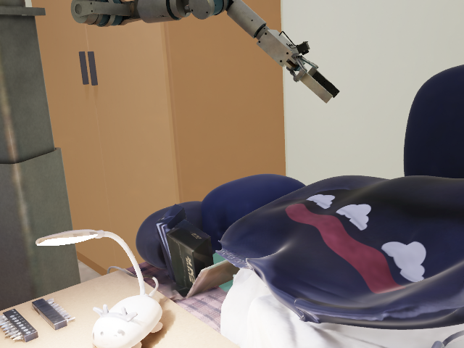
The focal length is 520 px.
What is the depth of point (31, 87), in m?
0.995
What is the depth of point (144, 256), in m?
0.866
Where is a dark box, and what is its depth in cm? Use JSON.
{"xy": [183, 239], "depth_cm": 79.0}
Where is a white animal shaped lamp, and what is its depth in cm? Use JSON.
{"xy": [130, 310], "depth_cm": 65.9}
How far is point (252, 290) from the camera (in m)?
0.712
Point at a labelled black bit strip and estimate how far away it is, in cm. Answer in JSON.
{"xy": [23, 330], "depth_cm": 68.3}
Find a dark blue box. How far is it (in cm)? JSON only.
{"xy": [178, 211], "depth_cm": 82.3}
